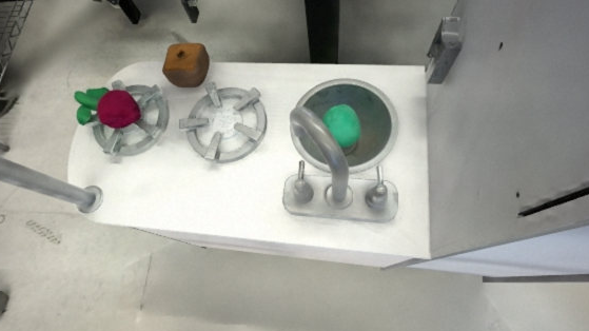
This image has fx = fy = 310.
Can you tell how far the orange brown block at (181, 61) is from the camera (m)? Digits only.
0.502
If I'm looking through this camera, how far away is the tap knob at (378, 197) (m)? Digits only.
0.394
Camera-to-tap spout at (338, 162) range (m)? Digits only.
0.316
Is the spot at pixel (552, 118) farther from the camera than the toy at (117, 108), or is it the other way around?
toy at (117, 108)
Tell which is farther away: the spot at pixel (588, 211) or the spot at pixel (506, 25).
spot at pixel (506, 25)
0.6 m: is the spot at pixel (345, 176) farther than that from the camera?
nope
